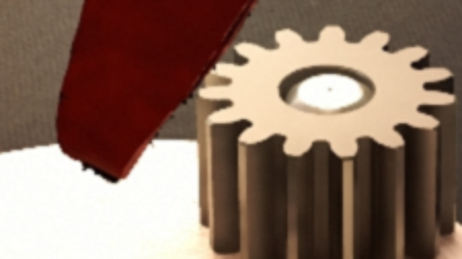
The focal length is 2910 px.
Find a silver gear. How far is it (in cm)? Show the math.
Location: (380, 192)
Edge pixels: (197, 158), (455, 158)
Size in the image = 455 - 197 = 258 px
True size ≈ 4.2 cm
Distance = focal length * true size / size in the image = 2910 * 4.2 / 258 = 47.4 cm
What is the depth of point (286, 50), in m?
0.484
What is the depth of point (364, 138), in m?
0.460
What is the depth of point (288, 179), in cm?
45.8
